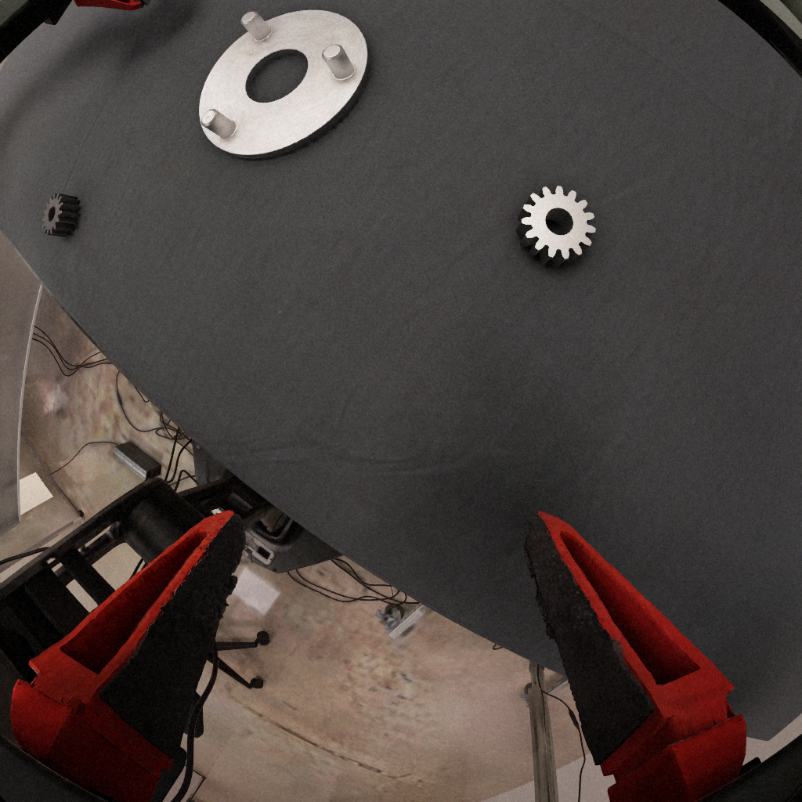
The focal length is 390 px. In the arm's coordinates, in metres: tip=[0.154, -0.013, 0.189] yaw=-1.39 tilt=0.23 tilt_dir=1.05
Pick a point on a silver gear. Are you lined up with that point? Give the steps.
Silver gear: pixel (554, 243)
Going straight down, the gripper lands at: (436, 408)
Gap right in the image ≈ 0.066 m
Gap up in the image ≈ 0.098 m
Image right, in the arm's axes = (cos(yaw), sin(yaw)) = (cos(-1.39), sin(-1.39)) = (0.180, -0.984)
Image up, in the arm's axes = (-sin(yaw), cos(yaw)) = (0.984, 0.180)
Move = gap right × image right + gap up × image up = 0.066 × (0.180, -0.984) + 0.098 × (0.984, 0.180) = (0.108, -0.047) m
Target = tip + move = (0.154, -0.013) + (0.108, -0.047) = (0.262, -0.060) m
Distance to move = √(0.108² + (-0.047)²) = 0.118 m
Lined up (within 0.02 m)? 0.118 ≥ 0.02, so no
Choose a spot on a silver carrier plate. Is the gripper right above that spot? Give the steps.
Silver carrier plate: pixel (337, 39)
Going straight down, the gripper lands at: (436, 408)
Gap right in the image ≈ -0.066 m
Gap up in the image ≈ 0.264 m
Image right, in the arm's axes = (cos(yaw), sin(yaw)) = (cos(-1.39), sin(-1.39)) = (0.180, -0.984)
Image up, in the arm's axes = (-sin(yaw), cos(yaw)) = (0.984, 0.180)
Move = gap right × image right + gap up × image up = -0.066 × (0.180, -0.984) + 0.264 × (0.984, 0.180) = (0.248, 0.112) m
Target = tip + move = (0.154, -0.013) + (0.248, 0.112) = (0.402, 0.099) m
Distance to move = √(0.248² + 0.112²) = 0.272 m
Lined up (within 0.02 m)? 0.272 ≥ 0.02, so no
